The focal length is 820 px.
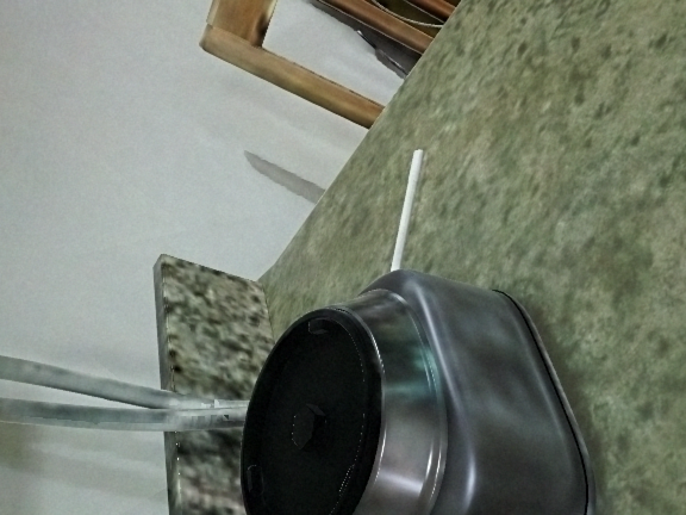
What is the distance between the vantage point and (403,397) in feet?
1.221

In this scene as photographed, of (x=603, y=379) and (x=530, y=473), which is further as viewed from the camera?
(x=603, y=379)

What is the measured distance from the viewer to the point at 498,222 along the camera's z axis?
1.674 ft

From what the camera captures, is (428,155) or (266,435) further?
(428,155)

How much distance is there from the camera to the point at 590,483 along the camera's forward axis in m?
0.386

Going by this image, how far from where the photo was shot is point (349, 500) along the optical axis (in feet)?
1.188

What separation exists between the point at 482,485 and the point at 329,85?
2.201 feet

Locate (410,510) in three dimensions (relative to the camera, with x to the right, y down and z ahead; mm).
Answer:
(30, 112, 362)

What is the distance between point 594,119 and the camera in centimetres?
46.5

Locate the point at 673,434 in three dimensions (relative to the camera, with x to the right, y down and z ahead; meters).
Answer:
(0.149, 0.080, 0.367)

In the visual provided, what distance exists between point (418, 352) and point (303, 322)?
76mm

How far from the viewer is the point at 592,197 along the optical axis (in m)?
0.450

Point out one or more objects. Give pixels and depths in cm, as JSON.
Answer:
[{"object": "wooden chair", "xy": [231, 19], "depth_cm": 91.2}, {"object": "thin white stick", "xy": [417, 166], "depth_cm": 59.8}]

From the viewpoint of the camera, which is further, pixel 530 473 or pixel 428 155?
pixel 428 155

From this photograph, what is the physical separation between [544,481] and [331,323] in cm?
13.2

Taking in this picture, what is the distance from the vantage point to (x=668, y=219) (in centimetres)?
40.3

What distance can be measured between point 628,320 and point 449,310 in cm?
8.9

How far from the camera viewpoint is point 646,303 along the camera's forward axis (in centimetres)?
40.0
